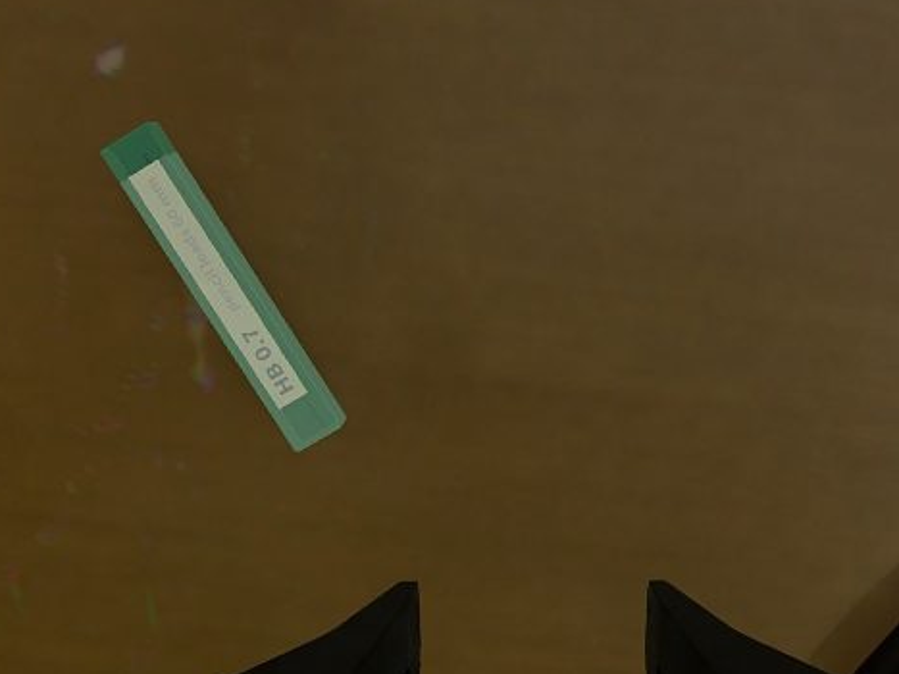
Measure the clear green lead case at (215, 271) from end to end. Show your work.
True span ≈ 6.5 cm
Edge pixels: (127, 135), (323, 437)
Apparent span = √((323 − 127)² + (437 − 135)²) = 360 px
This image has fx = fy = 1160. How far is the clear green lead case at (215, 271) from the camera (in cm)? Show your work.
Depth = focal length × true span / apparent span = 1160 × 6.5 / 360 = 20.9 cm
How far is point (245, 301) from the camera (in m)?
0.214
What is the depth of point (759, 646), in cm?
13.7
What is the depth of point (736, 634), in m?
0.143
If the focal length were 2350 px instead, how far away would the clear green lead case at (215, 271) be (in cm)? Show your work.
Depth = focal length × true span / apparent span = 2350 × 6.5 / 360 = 42.4 cm
